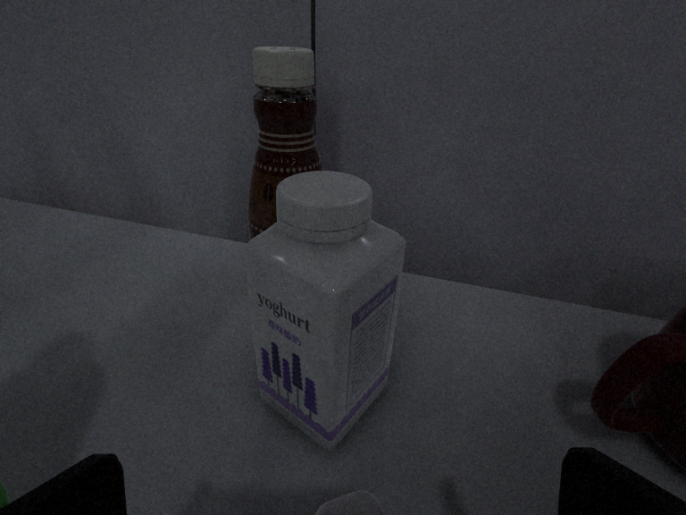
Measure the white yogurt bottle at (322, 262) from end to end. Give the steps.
Real span ≈ 12.7 cm
Endpoints: (301, 429), (334, 171)
Span in the image = sqrt((334 - 301)^2 + (429 - 171)^2) = 260 px
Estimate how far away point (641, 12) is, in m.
0.21
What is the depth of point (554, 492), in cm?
17.8
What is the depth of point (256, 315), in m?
0.18
